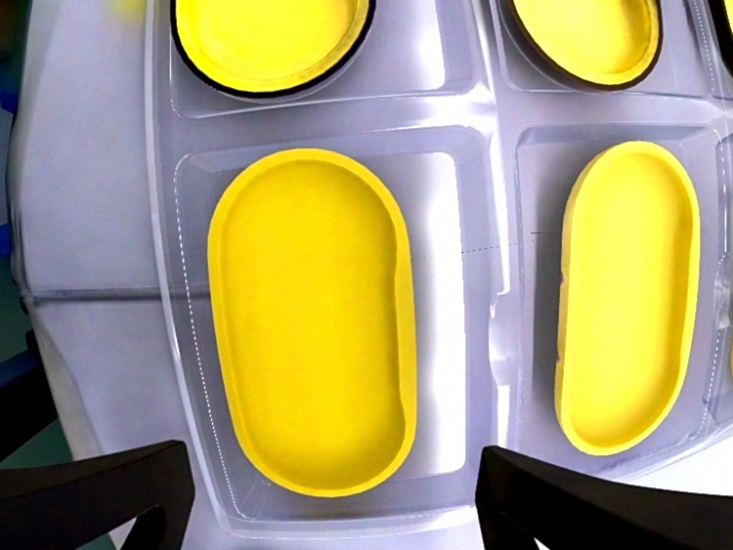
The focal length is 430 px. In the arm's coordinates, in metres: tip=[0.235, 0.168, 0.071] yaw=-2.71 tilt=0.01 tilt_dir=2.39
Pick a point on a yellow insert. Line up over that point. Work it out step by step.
Yellow insert: pixel (598, 362)
Where the gripper would land: (337, 414)
Error right in the picture ≈ 0.070 m
Error up in the picture ≈ 0.009 m
Picture right, in the arm's axes = (cos(yaw), sin(yaw)) = (cos(-2.71), sin(-2.71)) = (-0.908, -0.418)
Picture up, in the arm's axes = (-sin(yaw), cos(yaw)) = (0.418, -0.908)
Move = error right × picture right + error up × picture up = 0.070 × (-0.908, -0.418) + 0.009 × (0.418, -0.908) = (-0.060, -0.037) m
New position = tip + move = (0.235, 0.168) + (-0.060, -0.037) = (0.175, 0.131) m
Length of the move = √((-0.060)² + (-0.037)²) = 0.070 m
Lined up before the move (within 0.02 m)? 0.070 ≥ 0.02, so no
